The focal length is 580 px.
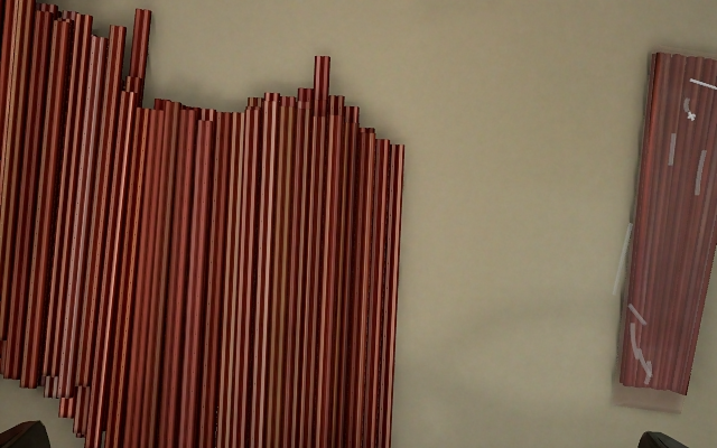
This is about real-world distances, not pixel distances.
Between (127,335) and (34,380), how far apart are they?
0.035 m

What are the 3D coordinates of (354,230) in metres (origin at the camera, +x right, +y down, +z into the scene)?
(-0.001, 0.002, 0.212)

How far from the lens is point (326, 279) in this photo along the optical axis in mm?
208

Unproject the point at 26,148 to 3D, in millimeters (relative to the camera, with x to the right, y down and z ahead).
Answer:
(-116, -27, 202)

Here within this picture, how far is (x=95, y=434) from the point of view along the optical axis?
0.684ft

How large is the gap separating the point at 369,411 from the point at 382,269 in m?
0.054

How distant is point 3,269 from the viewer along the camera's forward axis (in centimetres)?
20.3

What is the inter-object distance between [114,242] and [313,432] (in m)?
0.100

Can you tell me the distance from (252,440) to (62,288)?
0.088 metres

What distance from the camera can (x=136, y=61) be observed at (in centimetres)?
21.2

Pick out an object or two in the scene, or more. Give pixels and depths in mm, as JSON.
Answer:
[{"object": "red straw", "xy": [360, 348], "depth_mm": 209}]

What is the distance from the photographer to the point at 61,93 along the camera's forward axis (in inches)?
7.99

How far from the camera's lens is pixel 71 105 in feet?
0.674

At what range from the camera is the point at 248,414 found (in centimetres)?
20.9

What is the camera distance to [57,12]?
20.6 cm
